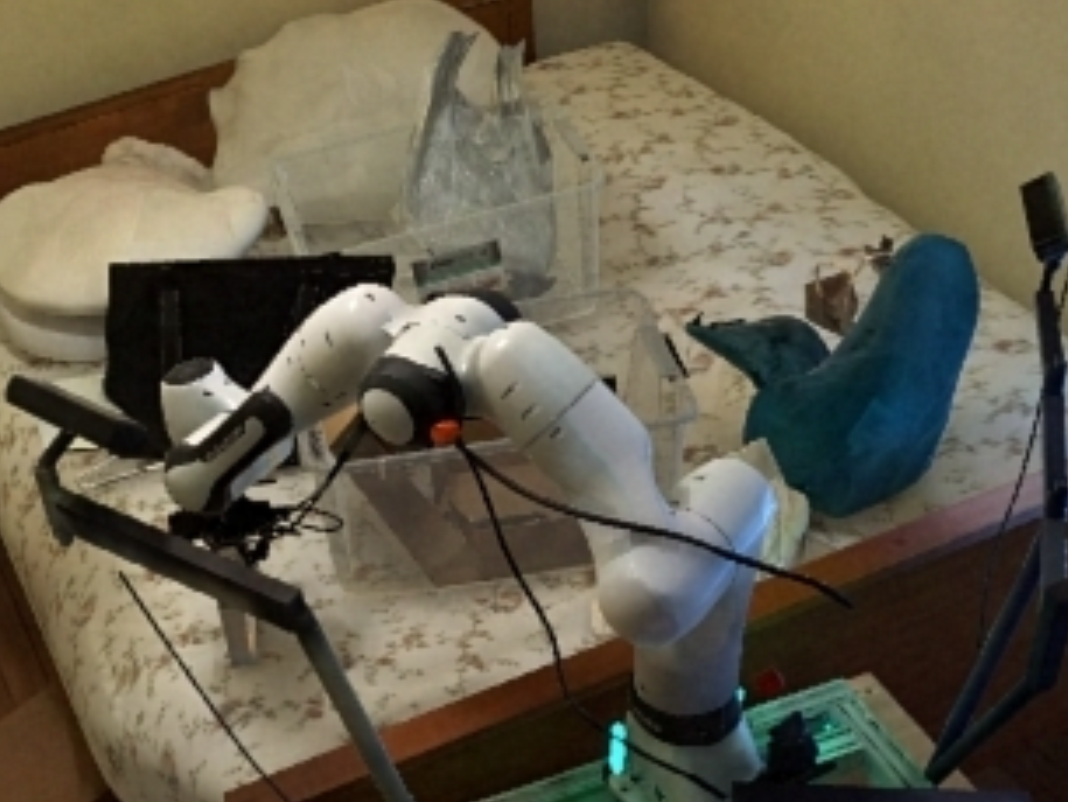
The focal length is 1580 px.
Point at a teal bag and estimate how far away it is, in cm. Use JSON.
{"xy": [880, 404], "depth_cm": 218.2}
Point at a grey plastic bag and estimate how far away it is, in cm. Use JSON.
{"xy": [442, 155], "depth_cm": 280.9}
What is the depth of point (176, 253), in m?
2.748
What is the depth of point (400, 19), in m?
3.252
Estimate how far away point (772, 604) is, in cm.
200.3
